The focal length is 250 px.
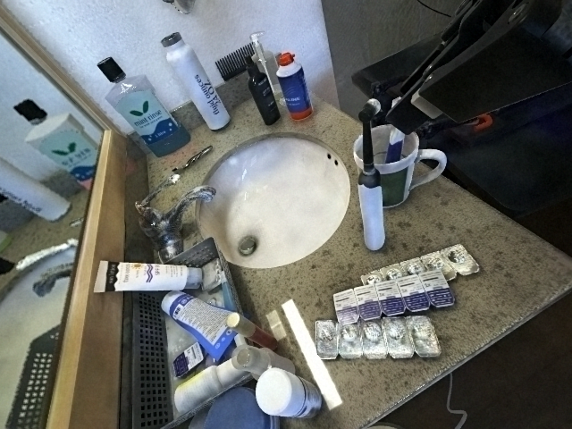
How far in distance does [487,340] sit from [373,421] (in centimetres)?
15.7

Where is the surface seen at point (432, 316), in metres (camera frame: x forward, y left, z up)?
(0.312, -0.184, -0.128)

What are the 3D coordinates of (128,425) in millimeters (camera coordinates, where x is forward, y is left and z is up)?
(290, 178, -239)

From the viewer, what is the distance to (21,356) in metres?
0.248

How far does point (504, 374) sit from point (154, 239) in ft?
4.078

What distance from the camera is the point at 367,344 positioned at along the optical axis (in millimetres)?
315

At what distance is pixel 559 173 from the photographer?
1.221 ft

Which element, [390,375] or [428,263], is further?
[428,263]

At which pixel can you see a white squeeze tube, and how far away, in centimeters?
(125,277), 37.8 centimeters

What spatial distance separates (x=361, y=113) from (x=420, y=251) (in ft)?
0.787

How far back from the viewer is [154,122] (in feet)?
2.370

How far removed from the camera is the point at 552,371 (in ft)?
2.818

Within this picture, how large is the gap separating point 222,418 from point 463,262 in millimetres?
346

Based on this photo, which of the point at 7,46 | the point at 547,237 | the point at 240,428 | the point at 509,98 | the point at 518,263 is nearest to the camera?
the point at 509,98

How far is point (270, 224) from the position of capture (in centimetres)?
68.2

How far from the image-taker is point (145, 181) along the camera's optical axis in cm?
71.4

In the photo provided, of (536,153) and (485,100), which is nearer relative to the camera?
(485,100)

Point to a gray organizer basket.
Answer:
(171,334)

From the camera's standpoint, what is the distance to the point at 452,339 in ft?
0.957
